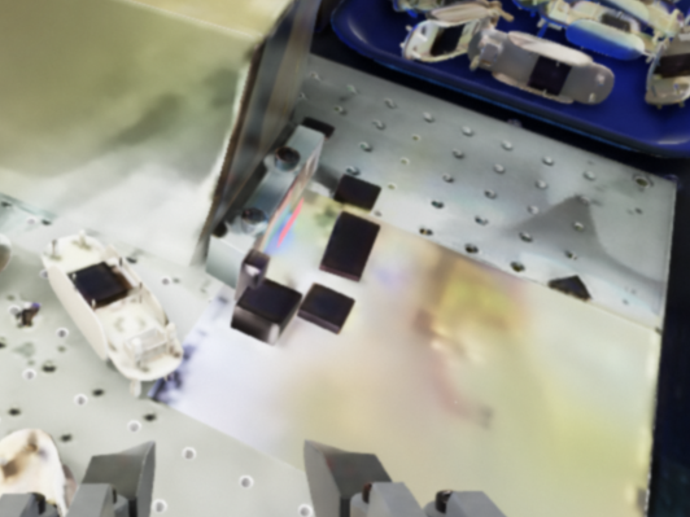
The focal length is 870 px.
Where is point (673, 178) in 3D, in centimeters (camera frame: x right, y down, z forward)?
(18.9, -4.9, 54.5)

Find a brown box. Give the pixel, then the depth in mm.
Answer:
(105,78), 348 mm

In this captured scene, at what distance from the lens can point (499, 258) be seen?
1.511ft

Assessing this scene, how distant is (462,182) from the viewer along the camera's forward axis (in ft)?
1.63

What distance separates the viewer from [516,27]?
0.65 meters

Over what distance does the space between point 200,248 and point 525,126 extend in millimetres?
258

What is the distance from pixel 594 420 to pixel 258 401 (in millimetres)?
147

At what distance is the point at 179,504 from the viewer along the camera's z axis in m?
0.32

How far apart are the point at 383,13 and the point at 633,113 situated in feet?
0.59

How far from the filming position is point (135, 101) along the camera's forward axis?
0.35 meters

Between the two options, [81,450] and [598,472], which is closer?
[81,450]

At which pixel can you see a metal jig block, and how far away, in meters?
(283, 183), 0.423 meters

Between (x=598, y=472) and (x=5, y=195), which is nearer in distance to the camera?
(x=598, y=472)

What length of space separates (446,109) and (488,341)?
181 mm

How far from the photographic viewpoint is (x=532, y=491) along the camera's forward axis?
368 millimetres

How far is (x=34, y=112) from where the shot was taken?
14.54 inches

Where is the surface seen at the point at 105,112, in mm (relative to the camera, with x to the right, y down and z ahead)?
(-103, -63, 359)

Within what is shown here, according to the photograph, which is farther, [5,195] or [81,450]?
[5,195]

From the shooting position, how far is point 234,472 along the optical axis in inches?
13.36
